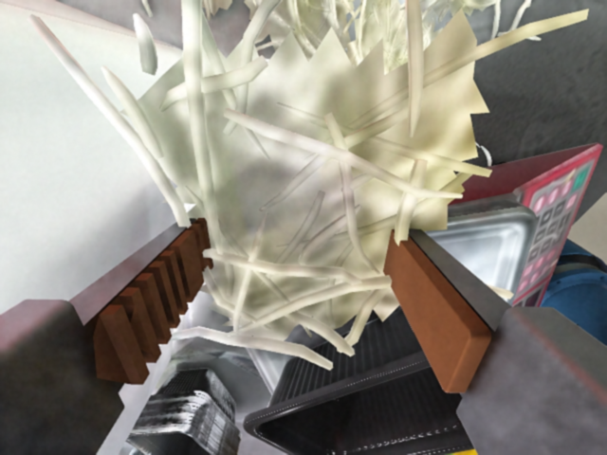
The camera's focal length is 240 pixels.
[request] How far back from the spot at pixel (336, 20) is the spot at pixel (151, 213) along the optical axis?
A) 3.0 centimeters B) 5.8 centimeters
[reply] A)
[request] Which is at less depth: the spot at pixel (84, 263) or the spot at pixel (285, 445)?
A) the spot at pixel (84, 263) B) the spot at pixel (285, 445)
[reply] A)
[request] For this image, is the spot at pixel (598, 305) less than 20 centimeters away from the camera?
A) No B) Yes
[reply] A)
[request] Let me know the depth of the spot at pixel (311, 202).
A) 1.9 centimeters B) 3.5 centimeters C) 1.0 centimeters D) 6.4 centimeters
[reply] D)
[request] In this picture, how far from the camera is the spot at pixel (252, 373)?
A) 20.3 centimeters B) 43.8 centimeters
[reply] B)
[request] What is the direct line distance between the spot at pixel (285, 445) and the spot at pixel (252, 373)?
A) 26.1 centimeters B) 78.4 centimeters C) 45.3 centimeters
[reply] A)
